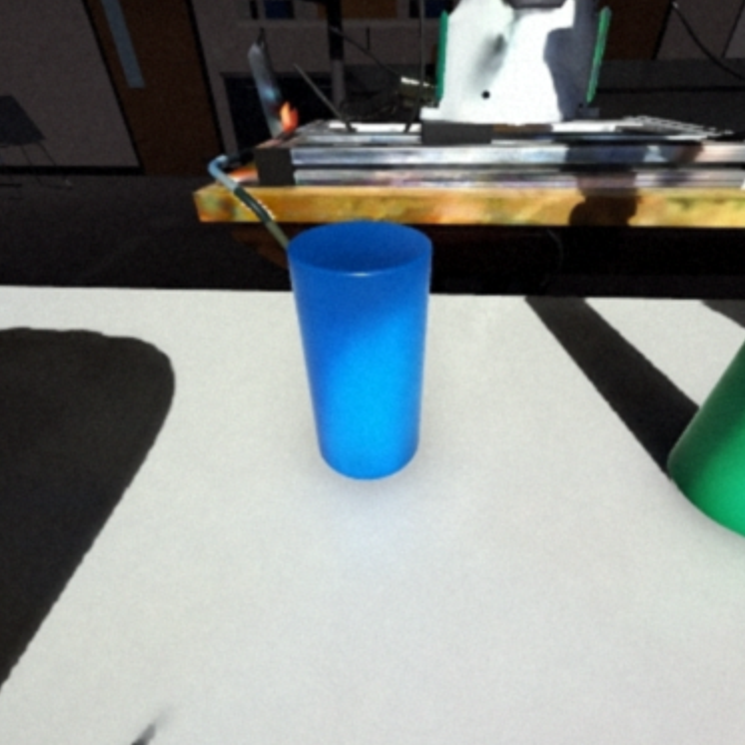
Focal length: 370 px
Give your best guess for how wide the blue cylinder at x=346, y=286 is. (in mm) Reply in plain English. Around 27 millimeters across.
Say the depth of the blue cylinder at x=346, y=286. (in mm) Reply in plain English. The camera is 66 millimeters from the blue cylinder at x=346, y=286.
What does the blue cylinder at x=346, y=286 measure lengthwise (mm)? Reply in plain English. Maybe 63 millimeters.
